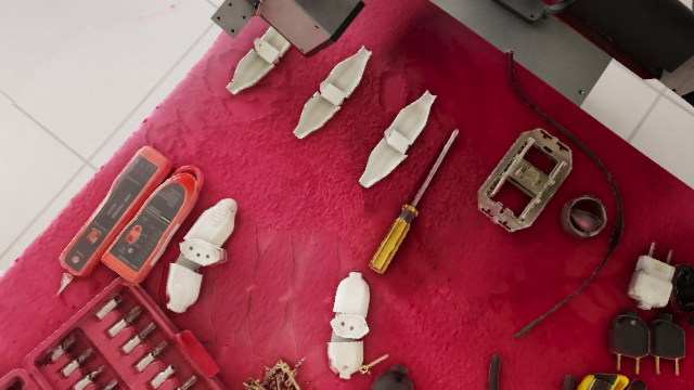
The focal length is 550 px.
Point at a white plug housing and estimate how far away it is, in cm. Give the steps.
Pixel: (346, 78)
Edge pixels: (296, 136), (366, 50)
Size in pixels = sqrt((366 - 296)^2 + (136 - 50)^2) = 111 px
Real size: about 12.6 cm
Depth = focal length * real size / size in pixels = 550 * 12.6 / 111 = 62.4 cm
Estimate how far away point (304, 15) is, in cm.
44.4
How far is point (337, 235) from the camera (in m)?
0.580
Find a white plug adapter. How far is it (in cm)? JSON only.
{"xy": [659, 274], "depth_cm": 56.3}
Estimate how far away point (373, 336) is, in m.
0.559
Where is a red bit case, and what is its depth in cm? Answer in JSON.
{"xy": [183, 347], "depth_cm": 53.3}
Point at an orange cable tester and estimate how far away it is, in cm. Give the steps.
Pixel: (141, 255)
Edge pixels: (118, 274), (196, 167)
Size in pixels = sqrt((196 - 118)^2 + (274 - 167)^2) = 132 px
Real size: about 13.2 cm
Depth = focal length * real size / size in pixels = 550 * 13.2 / 132 = 55.0 cm
